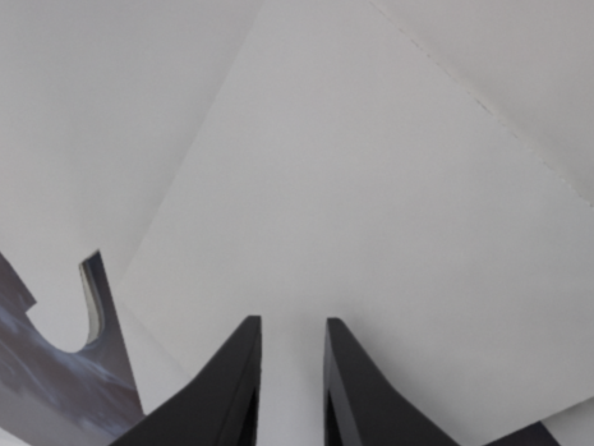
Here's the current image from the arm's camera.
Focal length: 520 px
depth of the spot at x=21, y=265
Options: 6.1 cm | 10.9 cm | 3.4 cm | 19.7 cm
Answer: 19.7 cm
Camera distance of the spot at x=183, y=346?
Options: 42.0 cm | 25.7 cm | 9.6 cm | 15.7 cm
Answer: 15.7 cm
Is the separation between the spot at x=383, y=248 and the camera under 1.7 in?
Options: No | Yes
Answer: No
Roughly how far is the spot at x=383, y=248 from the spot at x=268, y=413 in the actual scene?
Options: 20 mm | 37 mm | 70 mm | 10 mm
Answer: 70 mm
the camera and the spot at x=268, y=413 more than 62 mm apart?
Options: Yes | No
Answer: Yes
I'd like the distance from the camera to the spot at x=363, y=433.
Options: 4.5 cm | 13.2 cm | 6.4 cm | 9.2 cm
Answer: 6.4 cm
